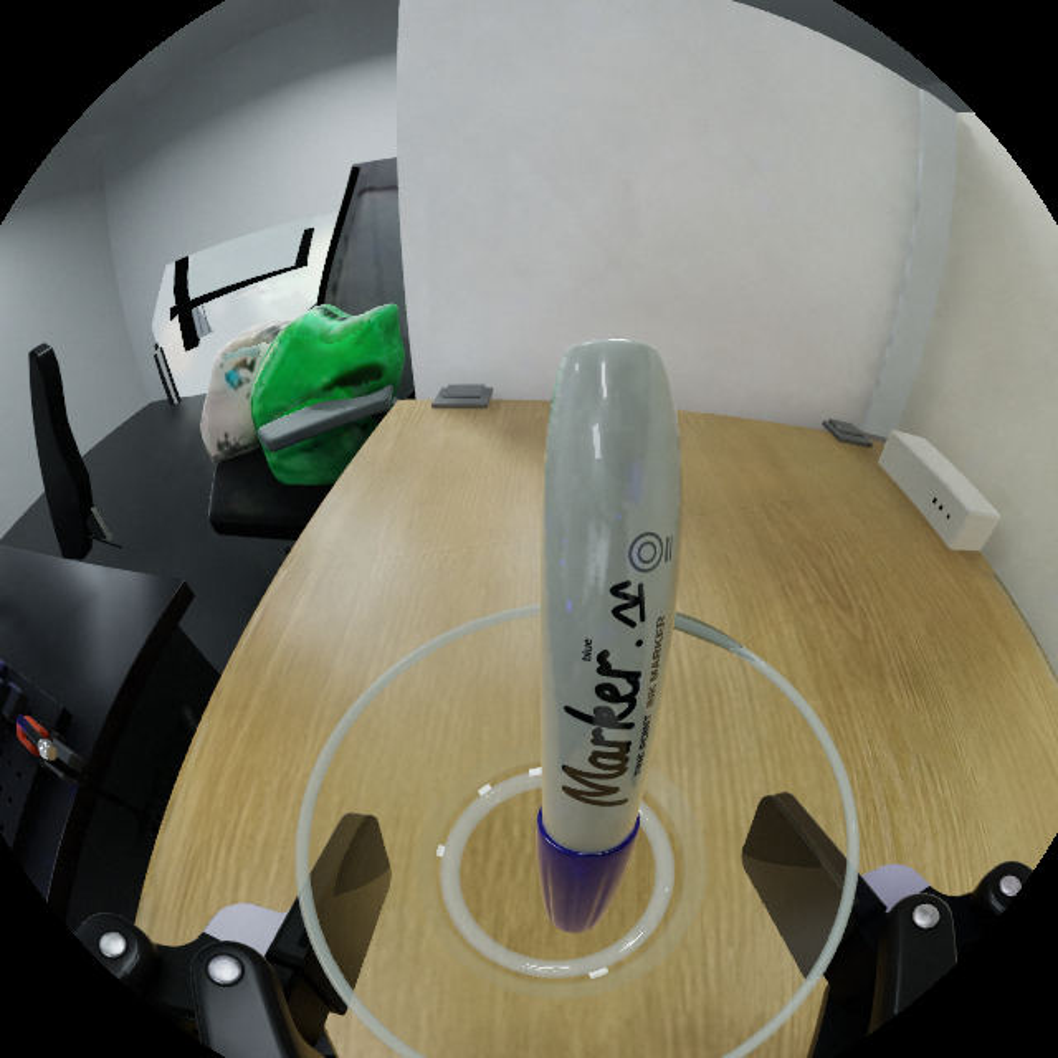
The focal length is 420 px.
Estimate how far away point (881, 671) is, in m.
0.21
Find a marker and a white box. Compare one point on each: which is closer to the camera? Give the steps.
Marker: pixel (590, 543), depth ≈ 5.0 cm
White box: pixel (946, 495), depth ≈ 30.3 cm
Compare the depths: 5.0 < 30.3
Answer: marker
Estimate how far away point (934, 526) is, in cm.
32.2
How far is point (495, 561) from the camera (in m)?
0.29
